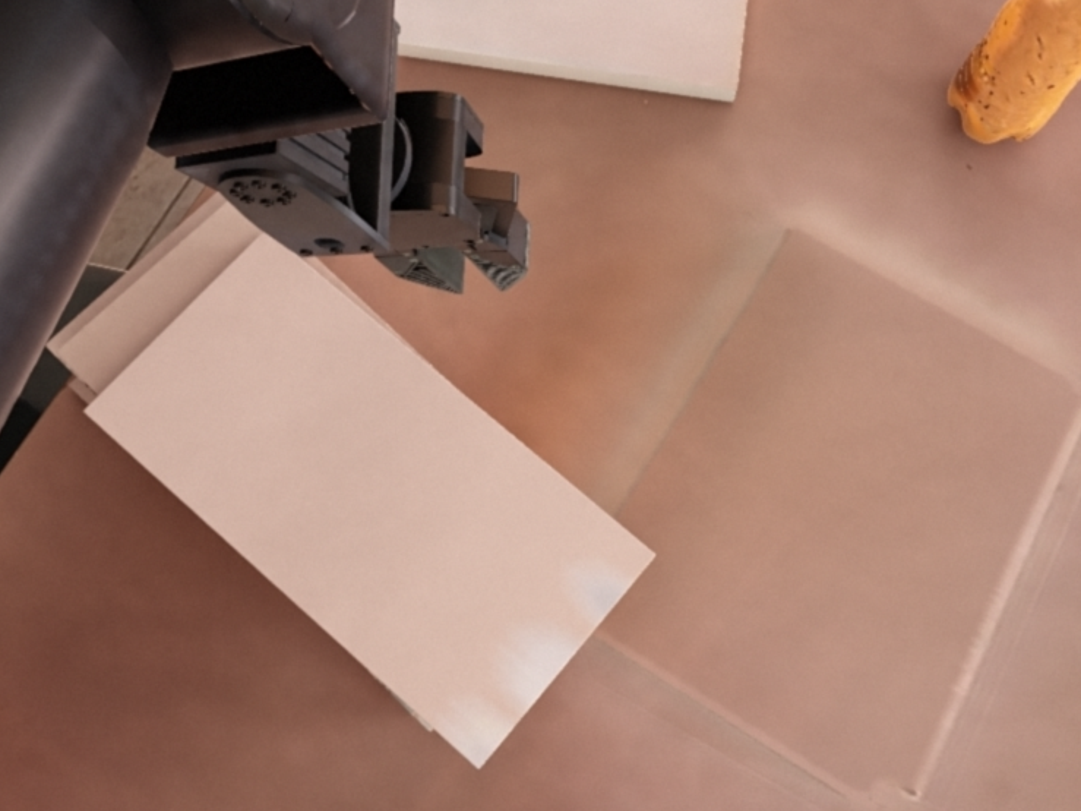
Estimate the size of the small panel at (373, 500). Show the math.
True size ≈ 29.6 cm
Opposite edges: (166, 327), (567, 662)
Size in pixels = sqrt((567 - 166)^2 + (662 - 327)^2) = 523 px
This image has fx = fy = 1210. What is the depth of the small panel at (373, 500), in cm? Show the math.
Distance = focal length * true size / size in pixels = 1210 * 29.6 / 523 = 68.5 cm
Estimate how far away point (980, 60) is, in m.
0.770
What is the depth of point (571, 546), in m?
0.662
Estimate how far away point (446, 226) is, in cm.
51.6
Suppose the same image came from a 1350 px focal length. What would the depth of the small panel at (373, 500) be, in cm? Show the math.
Distance = focal length * true size / size in pixels = 1350 * 29.6 / 523 = 76.4 cm
